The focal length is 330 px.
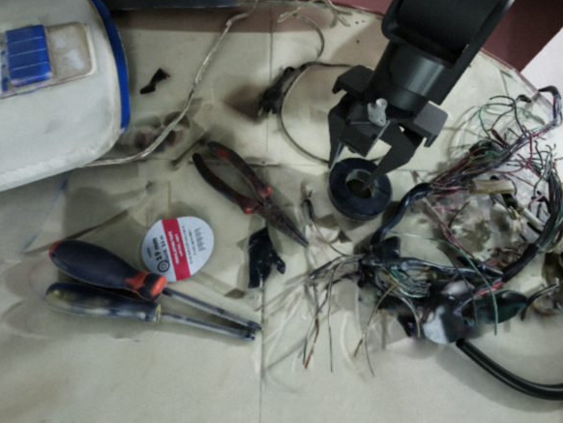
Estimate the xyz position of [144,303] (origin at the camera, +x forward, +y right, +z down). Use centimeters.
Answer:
(31.3, -12.8, 8.6)

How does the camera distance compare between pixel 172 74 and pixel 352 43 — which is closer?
pixel 172 74

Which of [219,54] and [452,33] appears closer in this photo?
[452,33]

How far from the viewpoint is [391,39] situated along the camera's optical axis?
263 millimetres

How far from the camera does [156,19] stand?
477 mm

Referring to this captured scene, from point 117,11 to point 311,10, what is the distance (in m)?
0.281

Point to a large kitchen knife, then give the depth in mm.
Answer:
(120,4), 469 mm

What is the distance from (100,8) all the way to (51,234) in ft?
0.957

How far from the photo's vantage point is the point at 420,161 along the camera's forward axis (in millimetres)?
414

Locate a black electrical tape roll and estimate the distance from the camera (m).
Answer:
[336, 186], 0.373 m

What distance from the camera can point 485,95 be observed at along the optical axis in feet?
1.515

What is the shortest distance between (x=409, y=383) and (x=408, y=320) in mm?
58

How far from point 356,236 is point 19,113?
0.370m

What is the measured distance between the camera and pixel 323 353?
322 mm

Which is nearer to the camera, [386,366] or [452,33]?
[452,33]

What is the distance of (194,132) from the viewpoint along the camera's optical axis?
409 mm

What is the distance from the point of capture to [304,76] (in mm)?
454

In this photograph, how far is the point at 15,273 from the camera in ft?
1.094

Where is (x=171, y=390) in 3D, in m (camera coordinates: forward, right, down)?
(0.303, -0.100, 0.163)
